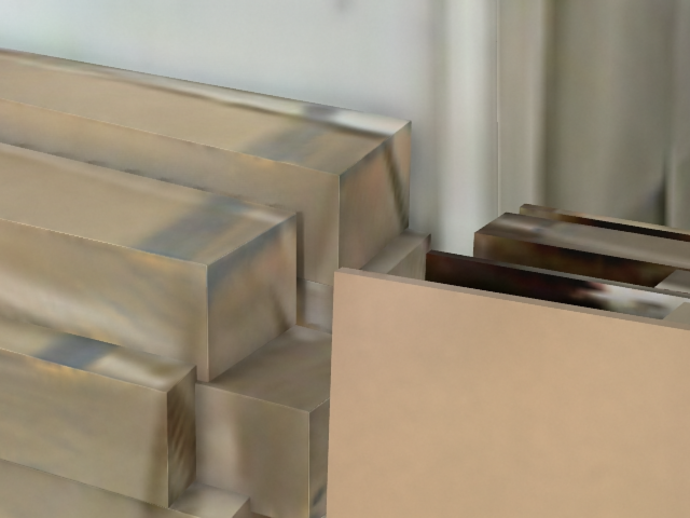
Along the viewing direction, how far away is the spot at pixel (527, 174)? [millimeters] Just the number.
771
Where along the depth axis is the spot at pixel (634, 479), counting from the camera? [millimeters] Just the number.
438
please estimate depth for the spot at pixel (65, 50)
[millimeters] Just the number.
838
